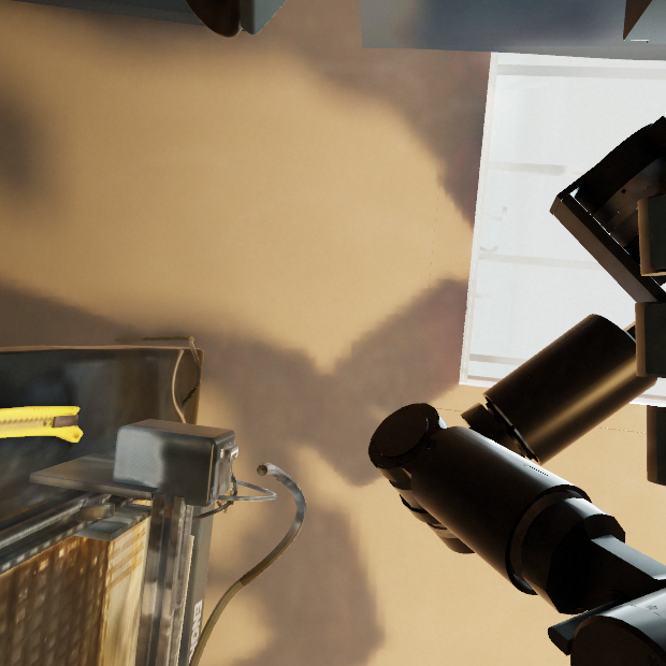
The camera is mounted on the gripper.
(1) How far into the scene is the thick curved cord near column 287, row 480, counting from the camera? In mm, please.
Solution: Roughly 371 mm
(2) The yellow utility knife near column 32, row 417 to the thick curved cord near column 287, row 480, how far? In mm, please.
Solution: Roughly 177 mm
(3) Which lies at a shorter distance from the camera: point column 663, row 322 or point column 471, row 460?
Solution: Point column 663, row 322
